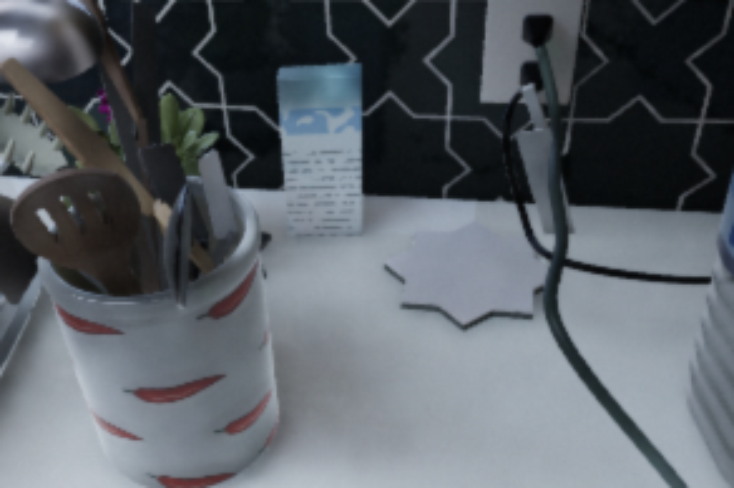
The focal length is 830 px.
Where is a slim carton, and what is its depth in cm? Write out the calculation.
Position in the image: (328, 174)
Endpoints: (282, 149), (361, 149)
Apparent size = 361 − 282 = 79 px
Physical size ≈ 7.0 cm
Distance = focal length × physical size ÷ apparent size = 830 × 7.0 ÷ 79 = 73.5 cm
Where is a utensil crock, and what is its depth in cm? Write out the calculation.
Position in the image: (177, 381)
Endpoints: (80, 387), (268, 318)
Apparent size = √((268 − 80)² + (387 − 318)²) = 200 px
Physical size ≈ 12.9 cm
Distance = focal length × physical size ÷ apparent size = 830 × 12.9 ÷ 200 = 53.5 cm
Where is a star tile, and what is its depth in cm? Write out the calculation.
Position in the image: (506, 267)
Endpoints: (405, 287), (542, 263)
Apparent size = √((542 − 405)² + (287 − 263)²) = 139 px
Physical size ≈ 12.2 cm
Distance = focal length × physical size ÷ apparent size = 830 × 12.2 ÷ 139 = 72.8 cm
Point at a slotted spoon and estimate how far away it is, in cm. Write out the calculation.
Position in the image: (104, 232)
Endpoints: (20, 239), (137, 229)
Apparent size = √((137 − 20)² + (239 − 229)²) = 117 px
Physical size ≈ 6.3 cm
Distance = focal length × physical size ÷ apparent size = 830 × 6.3 ÷ 117 = 44.7 cm
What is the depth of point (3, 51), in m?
0.49
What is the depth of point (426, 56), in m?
0.74
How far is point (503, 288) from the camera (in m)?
0.70
